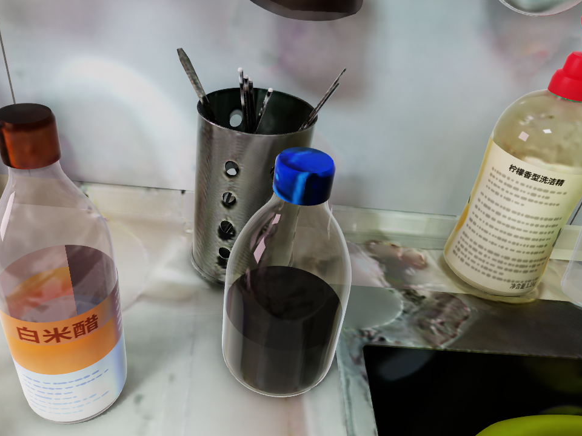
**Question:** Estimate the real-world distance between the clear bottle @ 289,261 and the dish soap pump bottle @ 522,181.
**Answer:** Approximately 239 mm.

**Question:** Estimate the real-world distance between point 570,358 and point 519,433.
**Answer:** Approximately 82 mm.

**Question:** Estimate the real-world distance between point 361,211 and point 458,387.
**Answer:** Approximately 199 mm.

